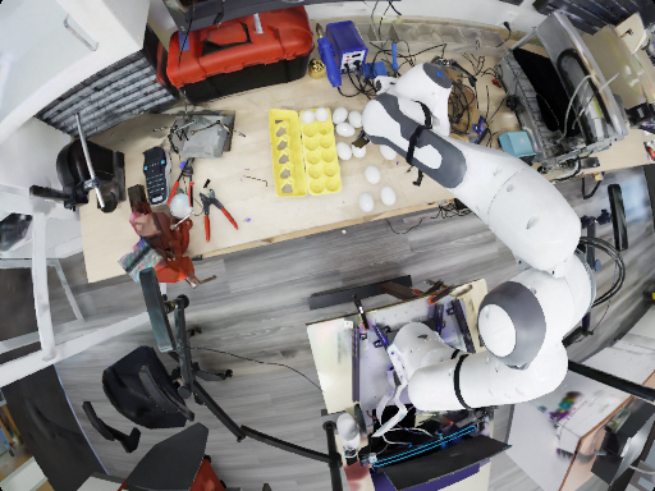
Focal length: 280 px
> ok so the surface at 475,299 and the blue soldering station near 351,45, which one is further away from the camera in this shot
surface at 475,299
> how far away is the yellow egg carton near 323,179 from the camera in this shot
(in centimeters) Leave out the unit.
84.1
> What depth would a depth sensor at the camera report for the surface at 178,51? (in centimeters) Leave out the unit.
63.8
